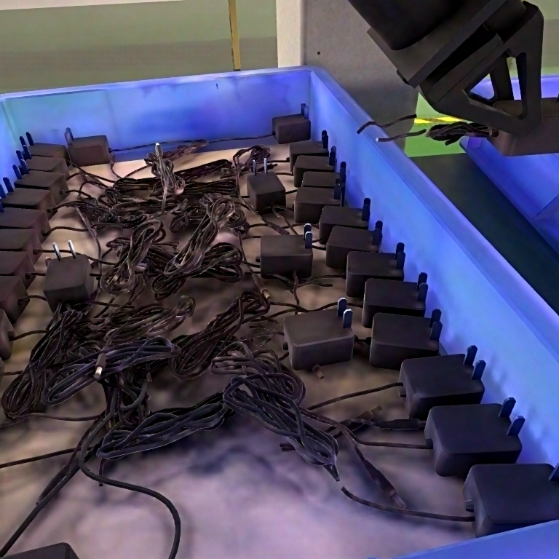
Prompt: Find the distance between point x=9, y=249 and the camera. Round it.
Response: 0.45 m

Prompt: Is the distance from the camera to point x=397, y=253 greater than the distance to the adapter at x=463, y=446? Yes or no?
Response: yes

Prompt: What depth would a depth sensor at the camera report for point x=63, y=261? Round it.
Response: 0.43 m

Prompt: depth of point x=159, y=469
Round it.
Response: 0.31 m

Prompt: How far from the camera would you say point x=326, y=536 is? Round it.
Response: 0.27 m

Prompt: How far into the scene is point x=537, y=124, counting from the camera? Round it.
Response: 0.31 m

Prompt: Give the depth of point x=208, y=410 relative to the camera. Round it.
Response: 0.31 m

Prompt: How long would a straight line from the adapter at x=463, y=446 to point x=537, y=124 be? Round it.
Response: 0.20 m

